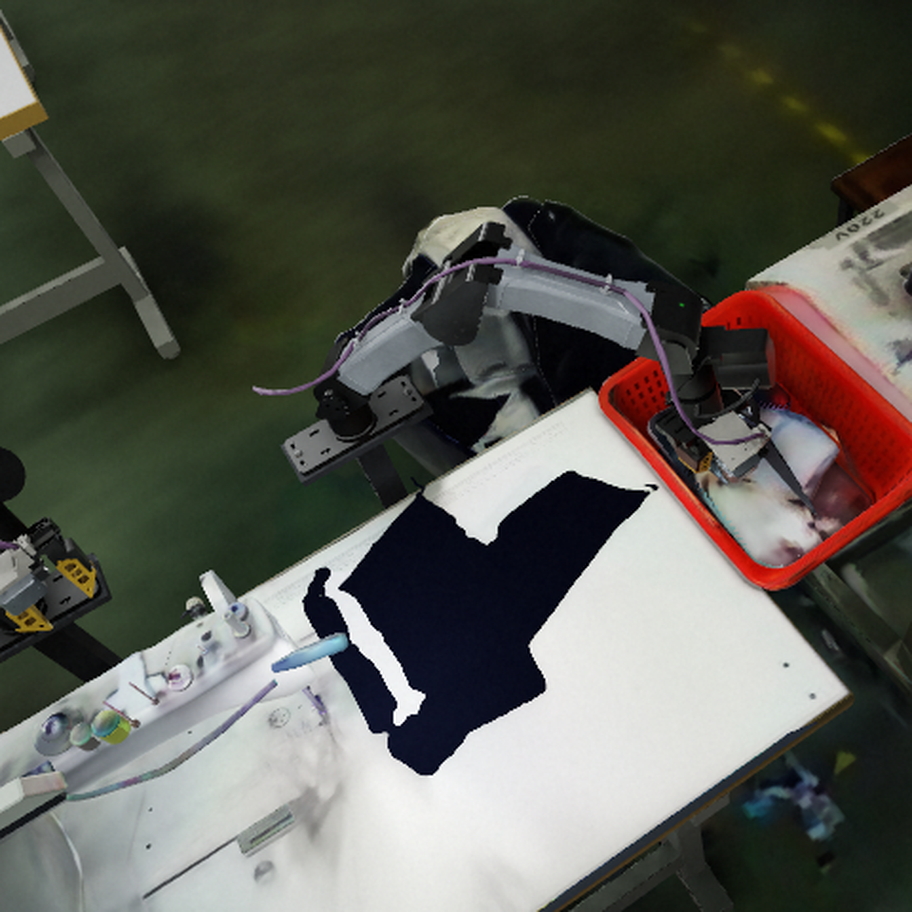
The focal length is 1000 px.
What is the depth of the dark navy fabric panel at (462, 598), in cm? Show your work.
Actual span ≈ 41.3 cm
Edges: (357, 702), (587, 477)
Span in pixels = √((587 - 357)² + (702 - 477)²) = 322 px
Depth = focal length × actual span / span in pixels = 1000 × 41.3 / 322 = 128.3 cm
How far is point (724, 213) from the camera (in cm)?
270.3
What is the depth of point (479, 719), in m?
1.190
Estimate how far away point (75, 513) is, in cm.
244.6
